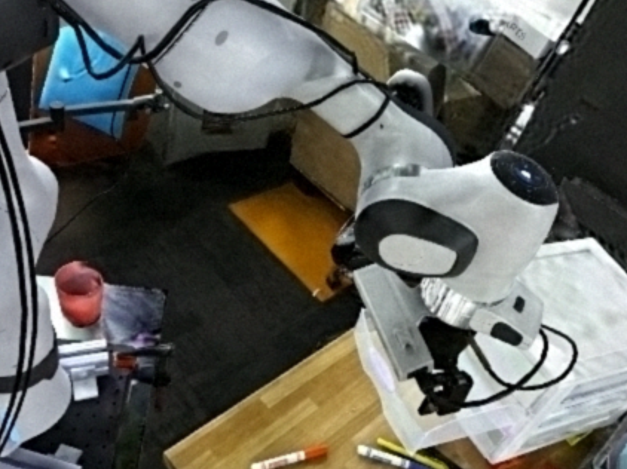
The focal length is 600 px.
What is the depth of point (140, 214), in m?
2.444
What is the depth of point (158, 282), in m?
2.206
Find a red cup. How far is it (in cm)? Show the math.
Pixel: (86, 299)
Endpoints: (78, 261), (78, 327)
Span in pixels = 327 - 261 = 66 px
Actual span ≈ 12.0 cm
Distance from the camera = focal length × actual span / span in pixels = 600 × 12.0 / 66 = 109.1 cm
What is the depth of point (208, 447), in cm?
100.4
